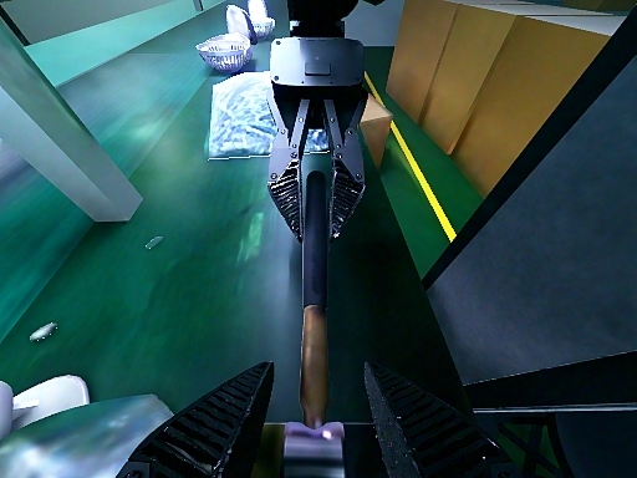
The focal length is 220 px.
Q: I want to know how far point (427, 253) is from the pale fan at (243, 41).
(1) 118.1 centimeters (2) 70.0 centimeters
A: (1)
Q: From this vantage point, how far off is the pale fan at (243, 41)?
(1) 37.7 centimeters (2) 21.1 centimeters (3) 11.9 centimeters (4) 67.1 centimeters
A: (4)
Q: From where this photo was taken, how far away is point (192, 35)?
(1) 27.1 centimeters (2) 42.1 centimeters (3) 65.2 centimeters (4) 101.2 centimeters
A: (4)
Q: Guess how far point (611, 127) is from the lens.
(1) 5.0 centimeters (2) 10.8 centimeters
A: (2)
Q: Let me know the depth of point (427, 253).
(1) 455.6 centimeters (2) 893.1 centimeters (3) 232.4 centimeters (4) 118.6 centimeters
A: (4)
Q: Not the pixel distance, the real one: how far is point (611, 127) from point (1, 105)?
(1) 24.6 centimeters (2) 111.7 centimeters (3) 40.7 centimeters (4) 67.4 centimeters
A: (3)
